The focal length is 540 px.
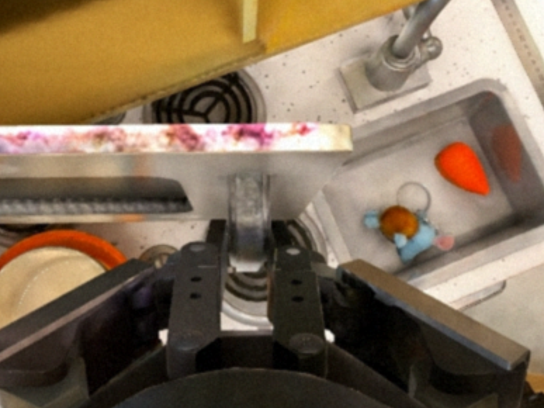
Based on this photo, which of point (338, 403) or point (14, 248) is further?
point (14, 248)

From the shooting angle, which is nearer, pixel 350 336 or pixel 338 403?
pixel 338 403

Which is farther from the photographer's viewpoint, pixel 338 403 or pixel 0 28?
pixel 0 28

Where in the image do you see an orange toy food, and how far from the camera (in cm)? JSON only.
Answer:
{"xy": [454, 155], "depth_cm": 64.7}

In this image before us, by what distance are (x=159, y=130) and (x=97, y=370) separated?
0.07 metres

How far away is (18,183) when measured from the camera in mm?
247

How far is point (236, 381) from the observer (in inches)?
3.11

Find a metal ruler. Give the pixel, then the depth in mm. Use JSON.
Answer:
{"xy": [541, 82], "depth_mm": 617}

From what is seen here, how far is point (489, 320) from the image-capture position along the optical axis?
1.14 m

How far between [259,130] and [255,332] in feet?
0.20

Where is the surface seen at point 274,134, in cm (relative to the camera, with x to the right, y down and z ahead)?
(0.1, -2.2, 16.7)

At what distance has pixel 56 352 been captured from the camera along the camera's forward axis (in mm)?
125

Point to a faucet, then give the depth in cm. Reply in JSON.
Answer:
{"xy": [421, 14], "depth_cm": 45.6}

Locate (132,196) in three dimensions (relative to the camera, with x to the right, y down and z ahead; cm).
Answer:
(-7.5, -0.4, 28.7)

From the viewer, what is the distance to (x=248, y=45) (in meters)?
0.34

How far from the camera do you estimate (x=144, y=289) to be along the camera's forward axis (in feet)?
0.52

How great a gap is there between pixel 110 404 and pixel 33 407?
1.8 centimetres

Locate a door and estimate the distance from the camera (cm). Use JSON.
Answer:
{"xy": [276, 172], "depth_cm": 19.6}

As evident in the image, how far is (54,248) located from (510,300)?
3.216ft

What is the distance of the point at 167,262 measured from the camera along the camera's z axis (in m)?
0.18

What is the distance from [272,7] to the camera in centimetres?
34.9
